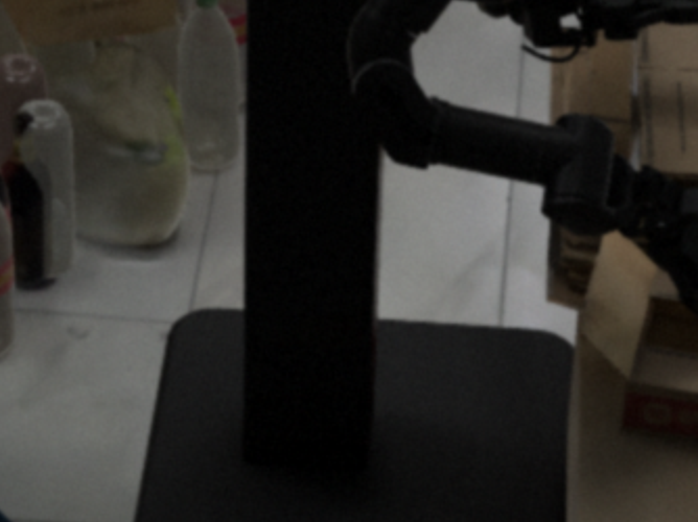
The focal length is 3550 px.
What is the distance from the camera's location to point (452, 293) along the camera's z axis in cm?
591.4

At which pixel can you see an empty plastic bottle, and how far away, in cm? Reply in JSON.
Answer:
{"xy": [207, 74], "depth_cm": 602.6}

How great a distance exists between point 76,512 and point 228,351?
1.304 feet

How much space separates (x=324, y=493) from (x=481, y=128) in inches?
35.87

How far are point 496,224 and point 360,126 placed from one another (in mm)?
1404

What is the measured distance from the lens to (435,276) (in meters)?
5.95

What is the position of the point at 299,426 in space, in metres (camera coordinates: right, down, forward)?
(-0.069, 0.234, 5.015)

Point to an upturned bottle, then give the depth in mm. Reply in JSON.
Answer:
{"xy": [49, 168], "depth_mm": 5767}

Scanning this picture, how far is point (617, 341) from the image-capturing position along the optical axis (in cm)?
443.7

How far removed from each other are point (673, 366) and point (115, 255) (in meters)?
1.72

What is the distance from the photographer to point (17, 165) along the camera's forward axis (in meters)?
5.77

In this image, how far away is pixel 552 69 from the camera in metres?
5.14

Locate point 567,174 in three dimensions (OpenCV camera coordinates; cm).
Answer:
(26.3, -10.5, 427.3)

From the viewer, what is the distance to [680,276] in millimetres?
4417

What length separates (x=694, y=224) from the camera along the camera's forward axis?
4421 millimetres

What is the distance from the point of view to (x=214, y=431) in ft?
16.80
